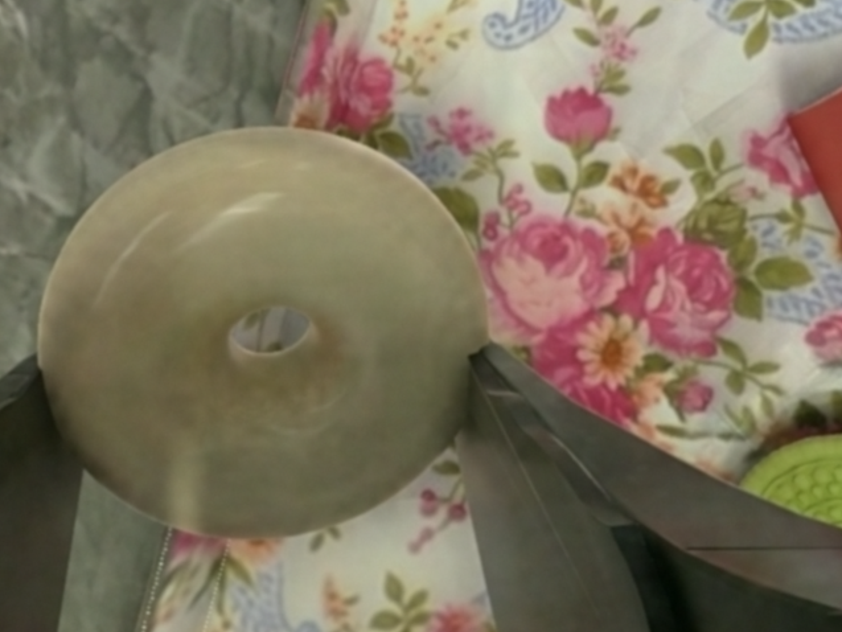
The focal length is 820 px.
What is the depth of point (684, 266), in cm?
19.5
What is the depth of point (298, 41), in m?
0.187
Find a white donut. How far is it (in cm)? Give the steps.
Position in the image: (366, 349)
Edge pixels: (49, 400), (478, 265)
Size in pixels = sqrt((478 - 49)**2 + (400 - 265)**2) = 450 px
Physical size ~ 6.7 cm
Distance = focal length * physical size / size in pixels = 820 * 6.7 / 450 = 12.2 cm
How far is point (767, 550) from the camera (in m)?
0.063
